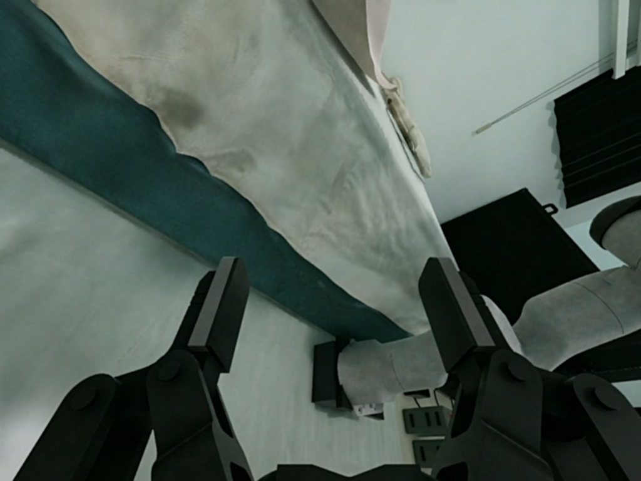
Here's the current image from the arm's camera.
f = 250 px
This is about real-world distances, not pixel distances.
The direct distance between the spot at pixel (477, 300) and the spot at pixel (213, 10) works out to 36.7 cm.
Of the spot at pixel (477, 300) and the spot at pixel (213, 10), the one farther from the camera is the spot at pixel (213, 10).
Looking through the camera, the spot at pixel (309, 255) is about 50.1 cm away.
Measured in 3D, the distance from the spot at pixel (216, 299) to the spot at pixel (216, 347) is 1.5 cm.
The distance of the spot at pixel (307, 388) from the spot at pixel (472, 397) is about 65.9 cm.
